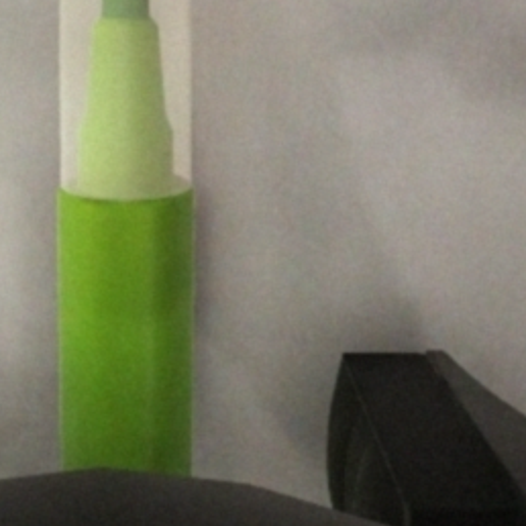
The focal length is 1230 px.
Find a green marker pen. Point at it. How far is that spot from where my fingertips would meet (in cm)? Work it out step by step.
Where the fingertips would meet: at (135, 433), depth ≈ 14.3 cm
Green marker pen: at (113, 370), depth ≈ 12.7 cm
Ahead = object depth − fingertip depth = 12.7 − 14.3 = -1.6 cm
Right of the fingertips ≈ -0.2 cm
Down from the fingertips ≈ -1.0 cm
Total distance = √(ahead² + right² + down²) = √((-1.6)² + (-0.2)² + (-1.0)²) = 1.9 cm
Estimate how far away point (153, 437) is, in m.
0.13
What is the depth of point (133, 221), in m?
0.12
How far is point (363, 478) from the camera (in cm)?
11.4
